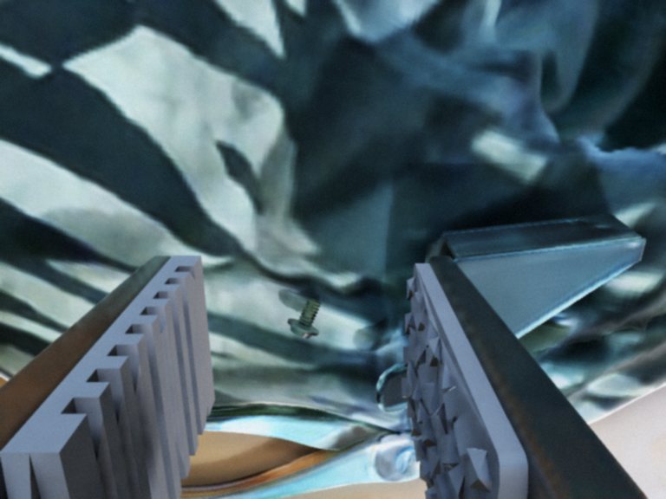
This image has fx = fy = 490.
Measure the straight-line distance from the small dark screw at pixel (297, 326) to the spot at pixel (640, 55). 4.5 inches
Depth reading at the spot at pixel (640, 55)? 4.9 inches
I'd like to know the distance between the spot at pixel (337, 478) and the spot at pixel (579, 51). 6.1 inches
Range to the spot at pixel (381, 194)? 5.5 inches
